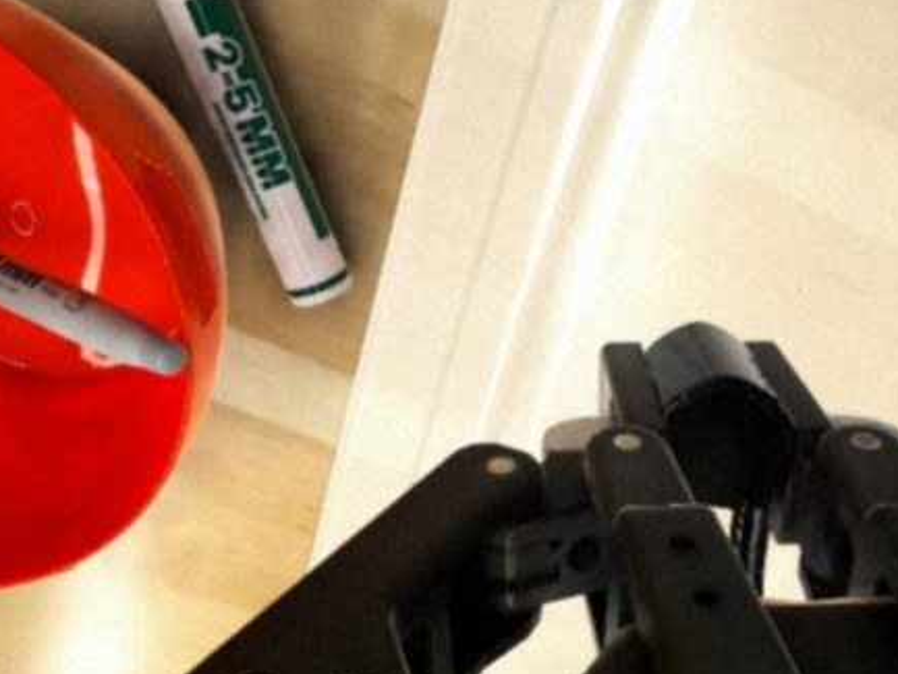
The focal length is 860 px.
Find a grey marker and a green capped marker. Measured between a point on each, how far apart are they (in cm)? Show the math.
Grey marker: pixel (57, 295), depth: about 18.1 cm
Green capped marker: pixel (260, 175), depth: about 22.0 cm
Offset across the image: about 4.7 cm
Depth offset = 22.0 - 18.1 = 3.9 cm
Distance = sqrt(offset across the image^2 + depth offset^2) = sqrt(4.7^2 + 3.9^2) = 6.1 cm
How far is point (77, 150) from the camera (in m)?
0.229
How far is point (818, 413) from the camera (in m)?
0.135
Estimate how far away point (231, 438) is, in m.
0.275
